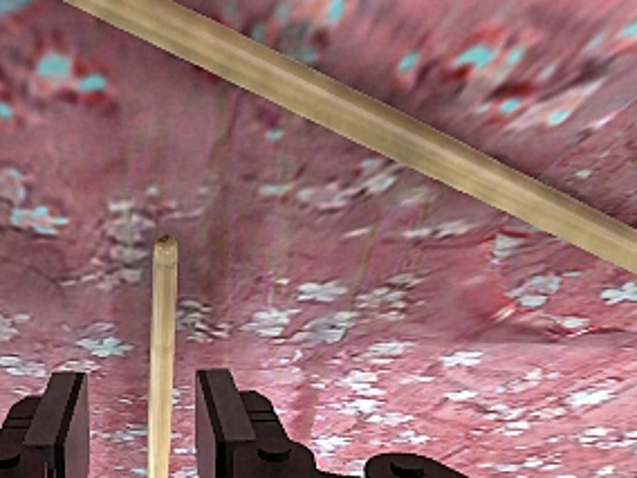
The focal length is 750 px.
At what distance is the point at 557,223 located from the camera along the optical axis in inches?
5.73

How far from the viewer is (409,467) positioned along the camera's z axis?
10.7cm

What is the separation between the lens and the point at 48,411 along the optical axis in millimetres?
122

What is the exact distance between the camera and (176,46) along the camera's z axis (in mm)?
98

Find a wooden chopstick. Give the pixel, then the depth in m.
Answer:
(162, 299), 0.152 m

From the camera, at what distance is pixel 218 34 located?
10.0 centimetres

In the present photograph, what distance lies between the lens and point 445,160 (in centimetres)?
12.6

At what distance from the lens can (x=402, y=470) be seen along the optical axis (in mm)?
107
